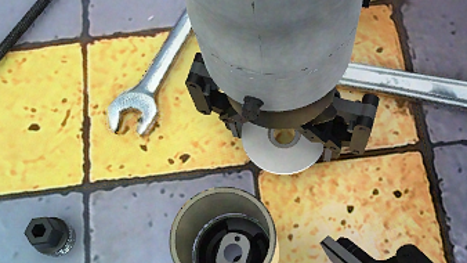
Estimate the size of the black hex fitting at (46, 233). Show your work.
Physical size ≈ 4.4 cm
Edges: (27, 224), (72, 246)
Apparent size = sqrt((72 - 27)^2 + (246 - 224)^2) = 50 px
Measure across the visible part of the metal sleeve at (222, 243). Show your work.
Physical size ≈ 7.0 cm
Edges: (168, 243), (277, 243)
Apparent size = 277 - 168 = 109 px
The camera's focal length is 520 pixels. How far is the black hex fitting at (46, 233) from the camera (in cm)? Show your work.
Depth = focal length * physical size / apparent size = 520 * 4.4 / 50 = 45.8 cm
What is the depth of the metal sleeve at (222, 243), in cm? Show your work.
Depth = focal length * physical size / apparent size = 520 * 7.0 / 109 = 33.4 cm
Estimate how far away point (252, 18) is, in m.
0.21
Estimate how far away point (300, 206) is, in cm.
46.0
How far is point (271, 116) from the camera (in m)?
0.32
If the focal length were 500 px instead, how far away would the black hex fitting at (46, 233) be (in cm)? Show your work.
Depth = focal length * physical size / apparent size = 500 * 4.4 / 50 = 44.0 cm
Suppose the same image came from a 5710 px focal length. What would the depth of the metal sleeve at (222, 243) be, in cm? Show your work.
Depth = focal length * physical size / apparent size = 5710 * 7.0 / 109 = 366.7 cm
